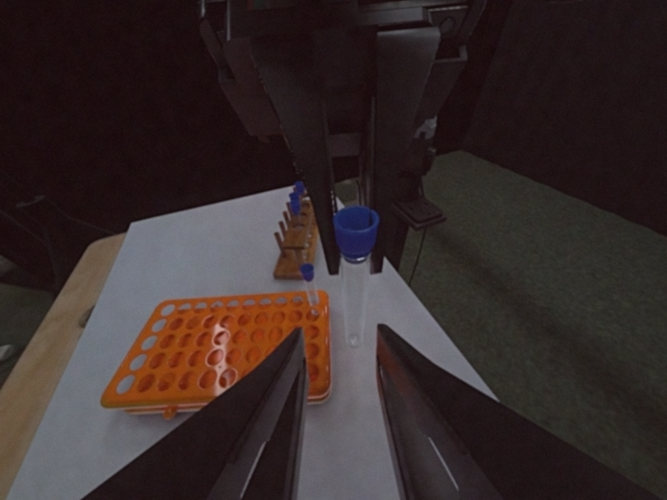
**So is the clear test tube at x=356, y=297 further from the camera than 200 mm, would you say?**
No.

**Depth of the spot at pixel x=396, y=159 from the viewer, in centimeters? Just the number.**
7

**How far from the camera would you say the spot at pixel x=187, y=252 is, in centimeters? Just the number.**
44

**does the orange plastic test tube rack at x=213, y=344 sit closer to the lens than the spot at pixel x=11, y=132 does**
Yes.

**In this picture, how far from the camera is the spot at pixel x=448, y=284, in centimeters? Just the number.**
101

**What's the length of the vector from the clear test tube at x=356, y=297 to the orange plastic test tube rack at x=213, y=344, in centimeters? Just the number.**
23

